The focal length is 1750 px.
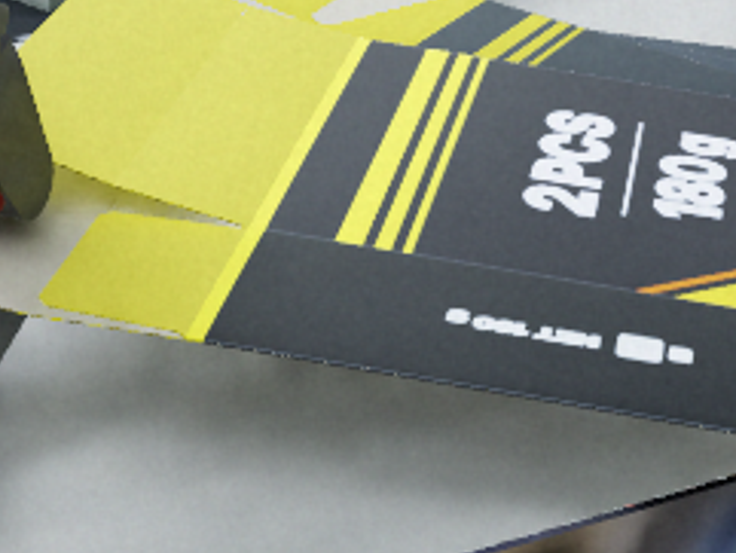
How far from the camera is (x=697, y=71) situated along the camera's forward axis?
0.570 metres

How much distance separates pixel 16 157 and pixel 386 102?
0.427ft

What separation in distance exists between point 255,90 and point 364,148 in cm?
4.3

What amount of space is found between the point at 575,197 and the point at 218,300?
0.368 feet

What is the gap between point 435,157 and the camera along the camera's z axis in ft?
1.614

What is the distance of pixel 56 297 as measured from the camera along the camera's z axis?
1.368 feet

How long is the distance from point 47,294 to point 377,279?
78 mm

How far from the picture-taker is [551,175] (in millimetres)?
487

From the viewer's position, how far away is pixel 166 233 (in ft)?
1.463

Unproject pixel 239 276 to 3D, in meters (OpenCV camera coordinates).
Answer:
(-0.031, 0.000, 0.429)

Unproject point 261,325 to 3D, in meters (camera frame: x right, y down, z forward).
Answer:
(-0.025, 0.011, 0.411)

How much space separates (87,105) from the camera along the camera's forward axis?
48.3 centimetres

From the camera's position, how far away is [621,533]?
0.426m

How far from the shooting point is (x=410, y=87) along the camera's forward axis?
1.743ft

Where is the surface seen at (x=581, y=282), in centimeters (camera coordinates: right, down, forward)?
(5.4, 0.1, 43.9)

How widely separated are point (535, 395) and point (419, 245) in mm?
69

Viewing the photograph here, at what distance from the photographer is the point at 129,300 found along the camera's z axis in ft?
1.370
